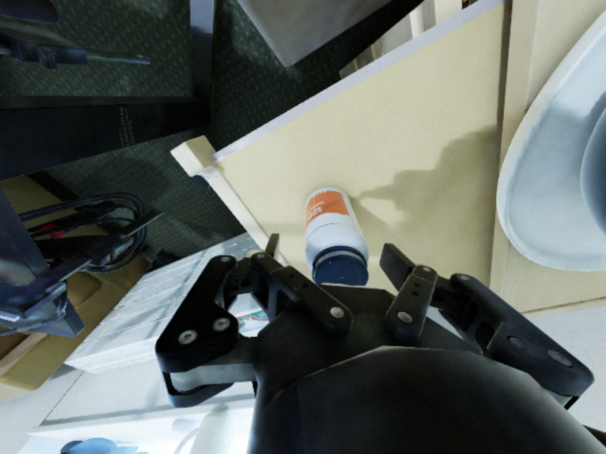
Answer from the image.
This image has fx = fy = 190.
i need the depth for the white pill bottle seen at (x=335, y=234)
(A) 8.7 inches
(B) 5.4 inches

B

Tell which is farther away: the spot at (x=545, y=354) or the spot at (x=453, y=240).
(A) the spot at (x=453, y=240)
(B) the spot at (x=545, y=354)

A

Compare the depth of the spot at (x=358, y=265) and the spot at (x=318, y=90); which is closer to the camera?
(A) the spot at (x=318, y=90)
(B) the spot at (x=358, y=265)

B

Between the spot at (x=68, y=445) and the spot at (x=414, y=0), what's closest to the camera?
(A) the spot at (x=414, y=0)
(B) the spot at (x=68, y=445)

A

